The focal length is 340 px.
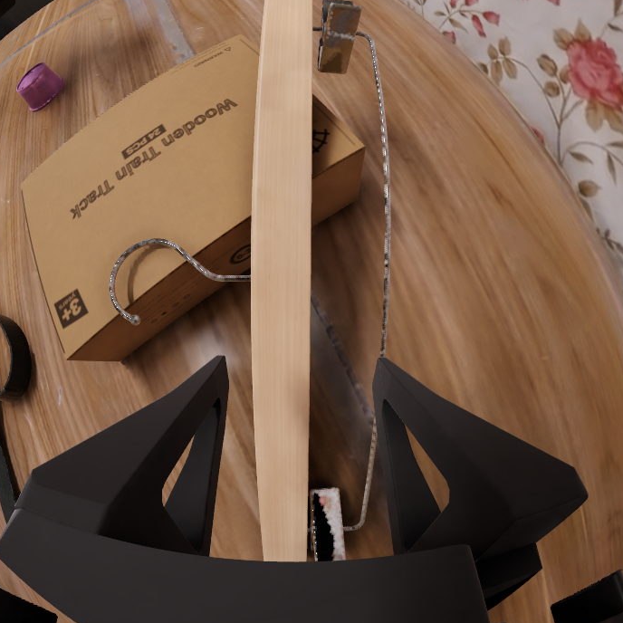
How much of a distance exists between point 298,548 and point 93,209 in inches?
9.39

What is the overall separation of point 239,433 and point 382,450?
0.128 m

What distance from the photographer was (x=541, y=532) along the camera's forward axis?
1.76 inches

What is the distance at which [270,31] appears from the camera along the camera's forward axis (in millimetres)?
134

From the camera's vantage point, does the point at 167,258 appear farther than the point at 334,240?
No

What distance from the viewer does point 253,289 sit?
15.0 cm

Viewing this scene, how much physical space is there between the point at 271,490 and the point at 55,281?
173 millimetres

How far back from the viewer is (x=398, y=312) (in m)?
0.212

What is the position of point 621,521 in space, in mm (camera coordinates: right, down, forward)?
(290, 195, 171)

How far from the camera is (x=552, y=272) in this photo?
0.213m

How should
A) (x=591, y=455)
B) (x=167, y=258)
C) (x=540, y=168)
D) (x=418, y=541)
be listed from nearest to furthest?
(x=418, y=541)
(x=167, y=258)
(x=591, y=455)
(x=540, y=168)

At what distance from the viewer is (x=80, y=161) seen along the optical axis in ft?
0.550

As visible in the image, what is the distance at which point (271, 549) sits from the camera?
169mm

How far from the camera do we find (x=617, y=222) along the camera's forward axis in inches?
7.82

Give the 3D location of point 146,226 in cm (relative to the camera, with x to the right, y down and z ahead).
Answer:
(-8.7, -4.5, 15.9)

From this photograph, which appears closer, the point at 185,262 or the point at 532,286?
the point at 185,262

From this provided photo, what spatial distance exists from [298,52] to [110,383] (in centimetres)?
24.5
